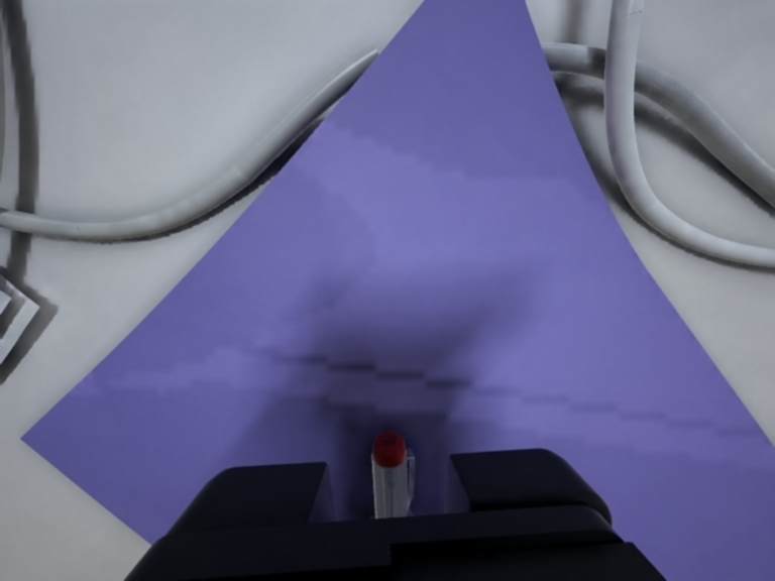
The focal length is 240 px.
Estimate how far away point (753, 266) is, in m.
0.11
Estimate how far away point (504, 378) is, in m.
0.11
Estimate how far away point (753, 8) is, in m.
0.10
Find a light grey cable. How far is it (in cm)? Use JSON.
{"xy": [728, 142], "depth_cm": 9.8}
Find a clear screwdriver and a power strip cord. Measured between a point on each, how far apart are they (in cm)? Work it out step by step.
Clear screwdriver: at (395, 498), depth ~ 10.2 cm
Power strip cord: at (160, 218), depth ~ 9.6 cm
Offset across the image ~ 14.7 cm
Depth offset = 10.2 - 9.6 = 0.6 cm
Distance = sqrt(offset across the image**2 + depth offset**2) = sqrt(14.7**2 + 0.6**2) = 14.7 cm
